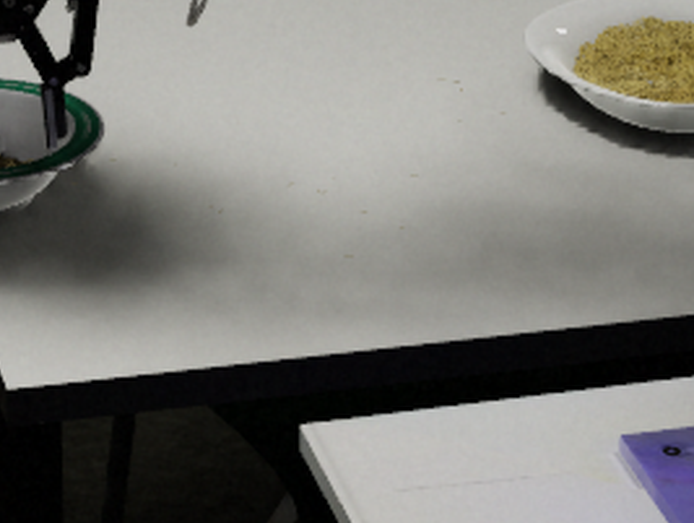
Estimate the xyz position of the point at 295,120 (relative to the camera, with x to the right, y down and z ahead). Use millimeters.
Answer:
(-35, -95, 2463)

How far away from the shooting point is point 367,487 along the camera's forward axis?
77.39 inches

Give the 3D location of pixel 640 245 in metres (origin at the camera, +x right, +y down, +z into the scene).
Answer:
(0.186, -0.010, 2.293)

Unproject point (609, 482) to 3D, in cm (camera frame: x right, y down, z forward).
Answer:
(14.3, 12.1, 197.3)

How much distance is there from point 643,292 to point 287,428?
499 mm

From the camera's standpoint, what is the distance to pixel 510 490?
1.97 metres

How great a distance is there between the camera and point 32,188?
230.3cm

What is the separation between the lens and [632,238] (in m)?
2.30

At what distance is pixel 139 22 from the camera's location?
2618 millimetres

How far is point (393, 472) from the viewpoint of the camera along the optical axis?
6.501 feet

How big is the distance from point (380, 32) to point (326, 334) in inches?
18.82

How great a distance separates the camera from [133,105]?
2483mm

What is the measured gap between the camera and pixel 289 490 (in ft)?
8.49

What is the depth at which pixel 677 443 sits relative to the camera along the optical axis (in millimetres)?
1991
